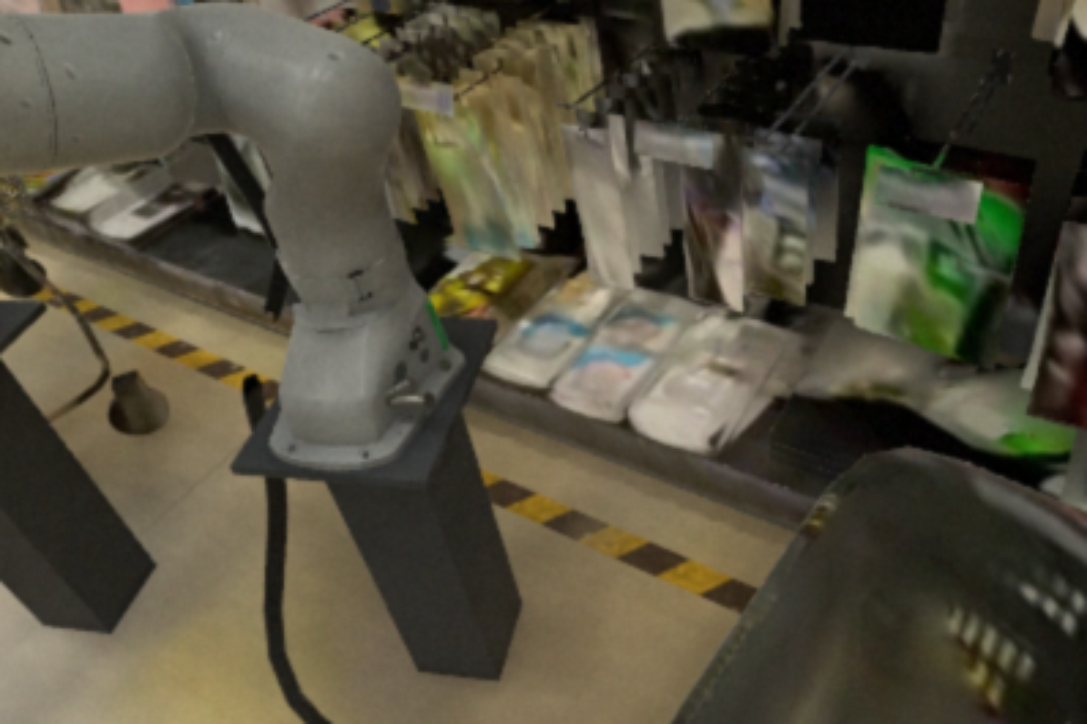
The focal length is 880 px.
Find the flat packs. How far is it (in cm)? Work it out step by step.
Position in the image: (711, 383)
Endpoints: (666, 357), (748, 406)
Size in the image = sqrt((748 - 666)**2 + (406 - 357)**2) = 96 px
Actual size ~ 15.4 cm
Distance from the camera = focal length * actual size / size in the image = 880 * 15.4 / 96 = 141.2 cm
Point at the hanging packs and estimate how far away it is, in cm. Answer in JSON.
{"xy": [796, 222], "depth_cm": 101.6}
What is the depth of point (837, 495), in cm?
91.4
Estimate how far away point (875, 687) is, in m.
1.13
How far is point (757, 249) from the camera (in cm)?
106.9
